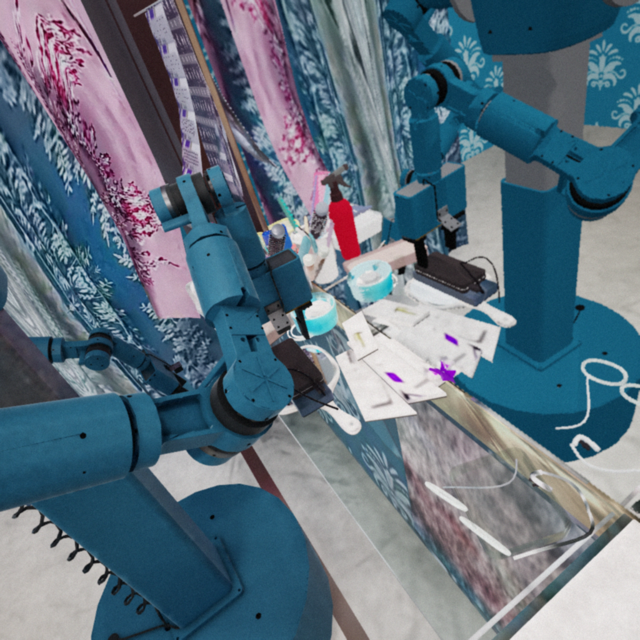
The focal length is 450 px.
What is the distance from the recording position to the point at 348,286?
2.981 ft

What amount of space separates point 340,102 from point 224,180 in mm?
185

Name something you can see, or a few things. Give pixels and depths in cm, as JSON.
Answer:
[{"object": "round black hair brush", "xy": [279, 232], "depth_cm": 92.7}]

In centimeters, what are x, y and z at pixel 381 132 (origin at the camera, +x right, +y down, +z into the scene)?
(7.5, -23.0, 55.5)

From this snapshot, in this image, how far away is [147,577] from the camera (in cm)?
91.1

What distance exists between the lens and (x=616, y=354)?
0.42 m

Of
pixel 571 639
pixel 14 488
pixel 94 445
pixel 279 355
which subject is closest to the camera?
pixel 14 488

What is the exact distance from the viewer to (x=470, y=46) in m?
0.39

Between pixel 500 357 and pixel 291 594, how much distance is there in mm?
801

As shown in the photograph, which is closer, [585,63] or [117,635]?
[585,63]

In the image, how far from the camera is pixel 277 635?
0.98 meters

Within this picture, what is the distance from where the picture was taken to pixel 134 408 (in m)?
0.42

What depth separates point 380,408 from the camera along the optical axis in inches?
28.70

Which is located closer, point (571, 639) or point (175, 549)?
point (571, 639)

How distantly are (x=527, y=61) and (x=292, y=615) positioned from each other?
3.611 feet

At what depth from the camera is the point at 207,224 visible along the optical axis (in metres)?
0.56

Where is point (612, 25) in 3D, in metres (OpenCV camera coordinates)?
(0.186, -0.188, 0.288)

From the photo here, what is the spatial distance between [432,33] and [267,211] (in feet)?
2.44
